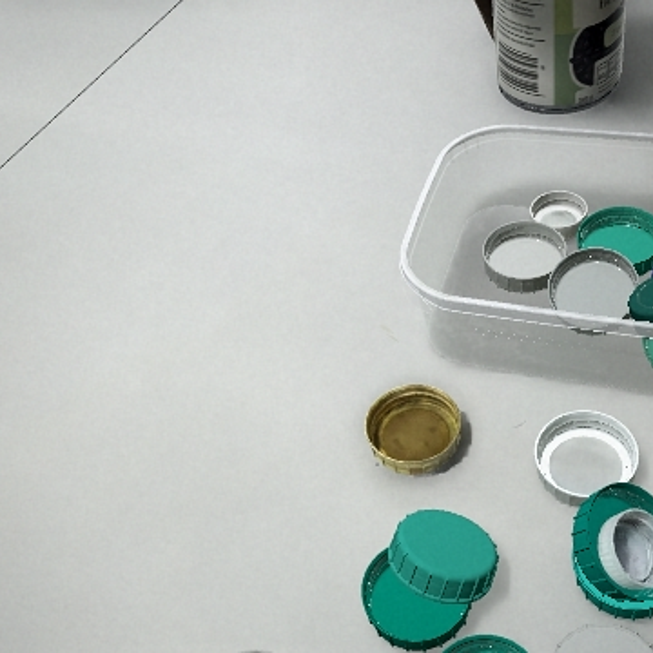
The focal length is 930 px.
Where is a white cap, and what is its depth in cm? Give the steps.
Pixel: (608, 454)
Opposite edges: (538, 472), (631, 434)
Span in pixels = sqrt((631 - 538)**2 + (472 - 434)**2) = 100 px
Physical span ~ 4.1 cm
Depth = focal length * physical span / span in pixels = 930 * 4.1 / 100 = 38.1 cm
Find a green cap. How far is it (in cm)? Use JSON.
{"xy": [623, 497], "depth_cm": 34.4}
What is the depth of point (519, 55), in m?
0.51
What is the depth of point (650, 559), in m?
0.34
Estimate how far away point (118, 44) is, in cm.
65.2
